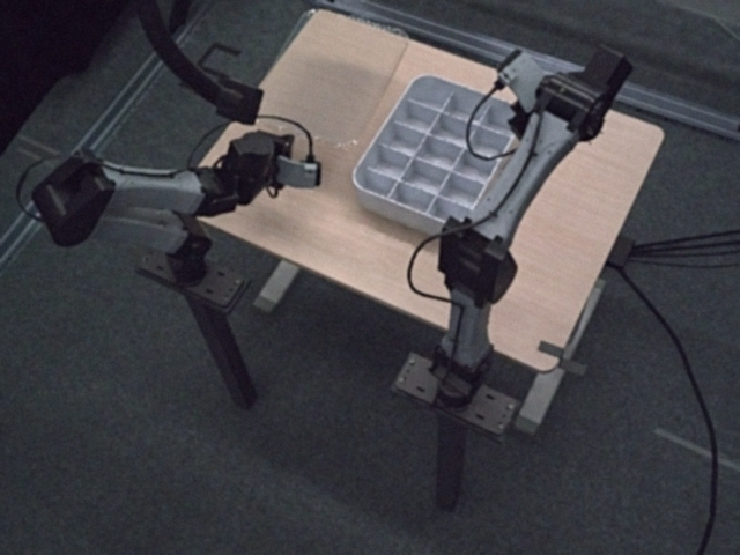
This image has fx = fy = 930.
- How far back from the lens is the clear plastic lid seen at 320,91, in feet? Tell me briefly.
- 5.9 feet.
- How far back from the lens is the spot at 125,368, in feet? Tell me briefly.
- 7.6 feet.
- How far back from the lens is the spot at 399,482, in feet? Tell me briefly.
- 7.0 feet.
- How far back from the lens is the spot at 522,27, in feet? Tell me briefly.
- 9.3 feet.
